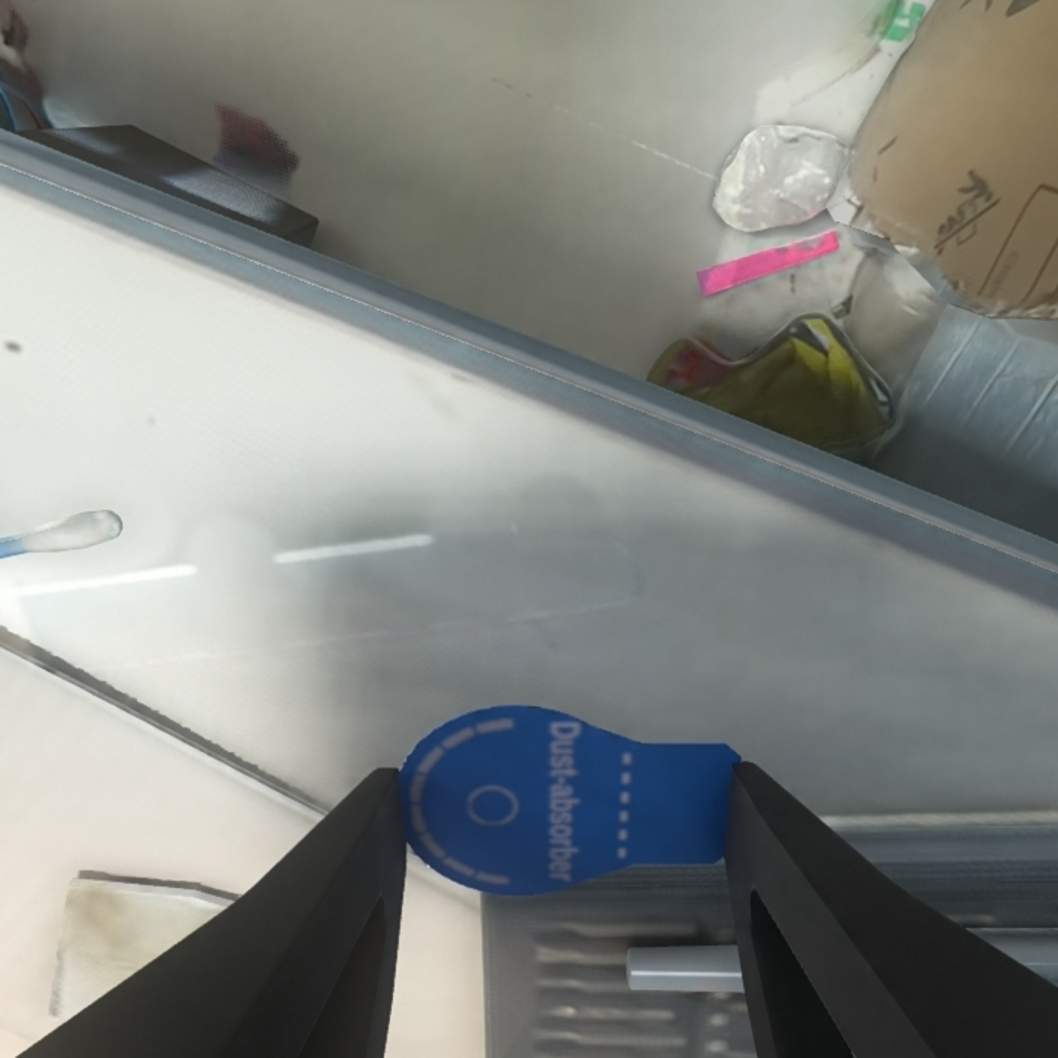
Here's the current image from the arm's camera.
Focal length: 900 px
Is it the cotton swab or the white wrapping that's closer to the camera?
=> the cotton swab
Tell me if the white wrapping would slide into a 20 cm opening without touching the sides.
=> yes
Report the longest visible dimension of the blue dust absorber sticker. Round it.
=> 4 cm
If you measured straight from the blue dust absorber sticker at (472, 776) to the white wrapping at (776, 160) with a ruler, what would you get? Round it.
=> 85 cm
